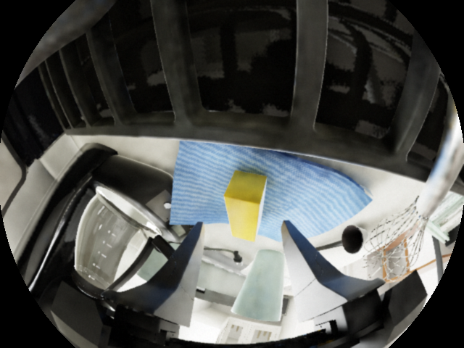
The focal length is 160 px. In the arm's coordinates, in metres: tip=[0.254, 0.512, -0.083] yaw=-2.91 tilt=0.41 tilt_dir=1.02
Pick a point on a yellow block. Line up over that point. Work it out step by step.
Yellow block: pixel (237, 202)
Going straight down, the gripper lands at: (248, 210)
Error right in the picture ≈ -0.008 m
Error up in the picture ≈ 0.008 m
Picture right, in the arm's axes = (cos(yaw), sin(yaw)) = (cos(-2.91), sin(-2.91)) = (-0.973, -0.230)
Picture up, in the arm's axes = (-sin(yaw), cos(yaw)) = (0.230, -0.973)
Move = error right * picture right + error up * picture up = -0.008 * (-0.973, -0.230) + 0.008 * (0.230, -0.973) = (0.010, -0.006) m
New position = tip + move = (0.254, 0.512) + (0.010, -0.006) = (0.264, 0.506) m
Distance to move = sqrt(0.010^2 + (-0.006)^2) = 0.012 m
Lined up before the move (within 0.02 m)? 0.012 < 0.02, so yes
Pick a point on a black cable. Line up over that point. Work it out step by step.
Black cable: pixel (235, 253)
Going straight down, the gripper lands at: (248, 210)
Error right in the picture ≈ -0.012 m
Error up in the picture ≈ -0.245 m
Picture right, in the arm's axes = (cos(yaw), sin(yaw)) = (cos(-2.91), sin(-2.91)) = (-0.973, -0.230)
Picture up, in the arm's axes = (-sin(yaw), cos(yaw)) = (0.230, -0.973)
Move = error right * picture right + error up * picture up = -0.012 * (-0.973, -0.230) + (-0.245) * (0.230, -0.973) = (-0.045, 0.241) m
New position = tip + move = (0.254, 0.512) + (-0.045, 0.241) = (0.209, 0.753) m
Distance to move = sqrt((-0.045)^2 + 0.241^2) = 0.245 m
Lined up before the move (within 0.02 m)? 0.245 >= 0.02, so no
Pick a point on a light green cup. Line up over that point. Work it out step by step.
Light green cup: pixel (267, 277)
Going straight down, the gripper lands at: (248, 210)
Error right in the picture ≈ 0.055 m
Error up in the picture ≈ -0.171 m
Picture right, in the arm's axes = (cos(yaw), sin(yaw)) = (cos(-2.91), sin(-2.91)) = (-0.973, -0.230)
Picture up, in the arm's axes = (-sin(yaw), cos(yaw)) = (0.230, -0.973)
Move = error right * picture right + error up * picture up = 0.055 * (-0.973, -0.230) + (-0.171) * (0.230, -0.973) = (-0.093, 0.154) m
New position = tip + move = (0.254, 0.512) + (-0.093, 0.154) = (0.161, 0.666) m
Distance to move = sqrt((-0.093)^2 + 0.154^2) = 0.180 m
Lined up before the move (within 0.02 m)? 0.180 >= 0.02, so no
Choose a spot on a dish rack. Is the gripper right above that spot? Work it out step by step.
Dish rack: pixel (219, 298)
Going straight down, the gripper lands at: (248, 210)
Error right in the picture ≈ -0.020 m
Error up in the picture ≈ -0.319 m
Picture right, in the arm's axes = (cos(yaw), sin(yaw)) = (cos(-2.91), sin(-2.91)) = (-0.973, -0.230)
Picture up, in the arm's axes = (-sin(yaw), cos(yaw)) = (0.230, -0.973)
Move = error right * picture right + error up * picture up = -0.020 * (-0.973, -0.230) + (-0.319) * (0.230, -0.973) = (-0.054, 0.315) m
New position = tip + move = (0.254, 0.512) + (-0.054, 0.315) = (0.200, 0.827) m
Distance to move = sqrt((-0.054)^2 + 0.315^2) = 0.320 m
Lined up (within 0.02 m)? 0.320 >= 0.02, so no
